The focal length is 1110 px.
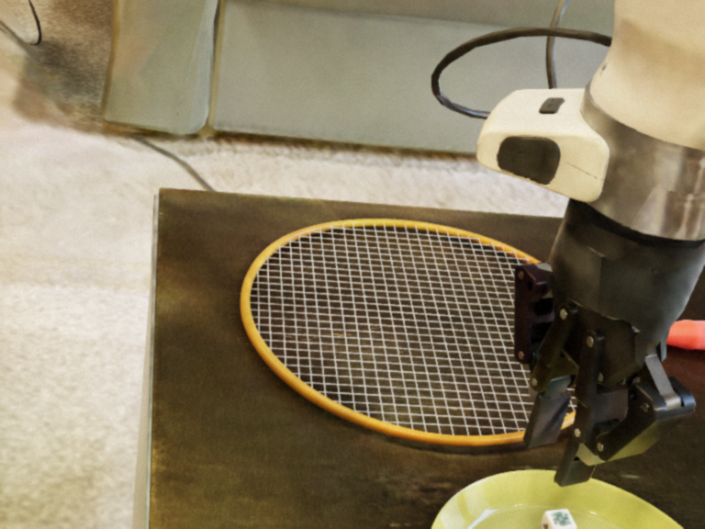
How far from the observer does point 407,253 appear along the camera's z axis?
974 millimetres

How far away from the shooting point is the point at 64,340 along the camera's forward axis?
1.43 m

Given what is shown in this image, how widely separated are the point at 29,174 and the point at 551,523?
128.3 centimetres

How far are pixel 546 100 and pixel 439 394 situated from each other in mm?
313

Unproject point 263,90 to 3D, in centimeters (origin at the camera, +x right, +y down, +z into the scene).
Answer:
(-14.8, -29.1, 184.8)

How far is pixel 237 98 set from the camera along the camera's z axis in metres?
1.85

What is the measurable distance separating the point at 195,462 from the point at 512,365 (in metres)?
0.27

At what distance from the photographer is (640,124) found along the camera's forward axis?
49.7 cm

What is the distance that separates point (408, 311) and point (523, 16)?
1094 mm

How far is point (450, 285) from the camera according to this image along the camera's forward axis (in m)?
0.94

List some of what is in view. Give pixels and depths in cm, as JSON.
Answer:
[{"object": "orange badminton racket", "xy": [321, 402], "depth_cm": 76.8}]

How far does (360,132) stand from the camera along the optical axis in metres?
1.92

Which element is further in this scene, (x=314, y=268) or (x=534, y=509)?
(x=314, y=268)

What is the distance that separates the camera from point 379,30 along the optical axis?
1.82 metres

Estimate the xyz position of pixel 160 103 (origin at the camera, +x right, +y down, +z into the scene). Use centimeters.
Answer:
(-31.8, -26.7, 183.1)

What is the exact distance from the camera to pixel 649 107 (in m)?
0.49

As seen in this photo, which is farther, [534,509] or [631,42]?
[534,509]

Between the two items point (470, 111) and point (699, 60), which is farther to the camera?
point (470, 111)
